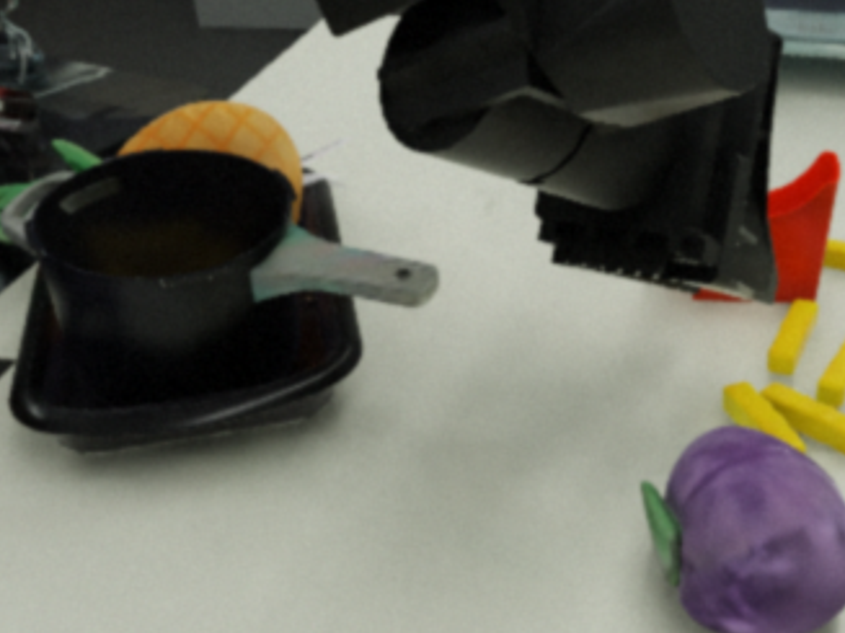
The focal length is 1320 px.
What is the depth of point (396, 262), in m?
0.56
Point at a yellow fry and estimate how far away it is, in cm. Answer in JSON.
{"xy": [794, 344], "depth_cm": 59.8}
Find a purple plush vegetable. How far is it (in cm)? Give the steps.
Location: (784, 528)
Endpoints: (690, 441), (815, 630)
Size in pixels = √((815 - 690)² + (630 - 441)²) = 227 px
True size ≈ 7.8 cm
Depth = focal length · true size / size in pixels = 1320 · 7.8 / 227 = 45.4 cm
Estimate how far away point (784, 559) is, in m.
0.42
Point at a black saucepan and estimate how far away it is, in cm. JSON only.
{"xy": [182, 259], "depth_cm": 65.5}
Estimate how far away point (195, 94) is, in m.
0.94
